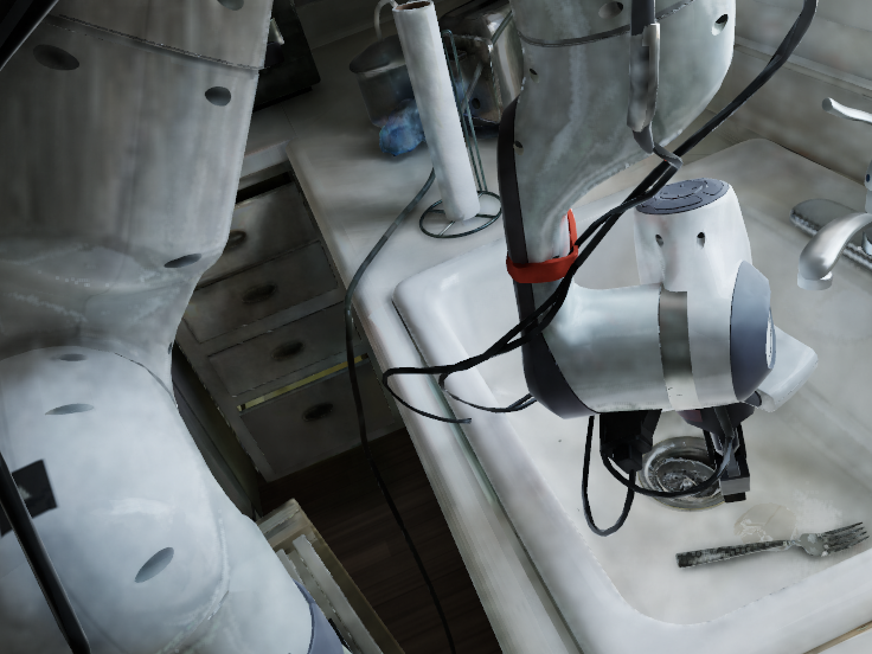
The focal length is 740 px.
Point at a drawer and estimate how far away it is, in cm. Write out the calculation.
Pixel: (270, 292)
Endpoints: (186, 320), (328, 263)
Size in the image = √((328 - 186)² + (320 - 263)²) = 153 px
True size ≈ 33.9 cm
Distance = focal length · true size / size in the image = 740 · 33.9 / 153 = 164.0 cm
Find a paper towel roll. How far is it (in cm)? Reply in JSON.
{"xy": [453, 162], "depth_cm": 99.8}
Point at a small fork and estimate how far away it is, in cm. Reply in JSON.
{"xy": [698, 557], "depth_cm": 77.6}
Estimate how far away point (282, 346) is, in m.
1.75
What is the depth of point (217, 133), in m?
0.28
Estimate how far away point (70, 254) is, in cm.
27.5
